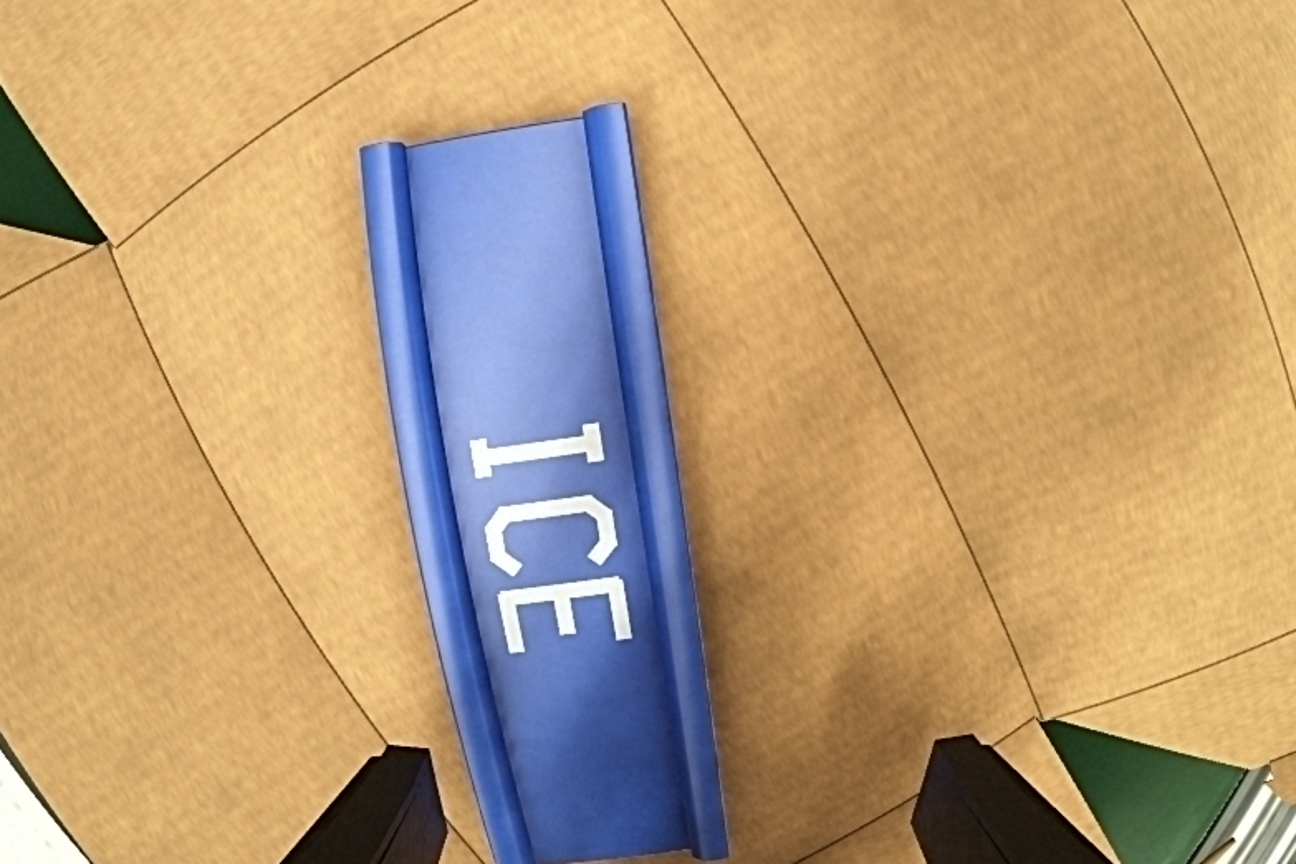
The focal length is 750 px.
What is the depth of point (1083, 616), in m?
0.174
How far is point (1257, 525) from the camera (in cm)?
14.5
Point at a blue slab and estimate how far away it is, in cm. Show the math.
Position in the image: (571, 504)
Endpoints: (409, 518), (680, 479)
Size in pixels = √((680 − 409)² + (518 − 479)²) = 274 px
True size ≈ 6.2 cm
Depth = focal length × true size / size in pixels = 750 × 6.2 / 274 = 17.0 cm
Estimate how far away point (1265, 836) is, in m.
0.217
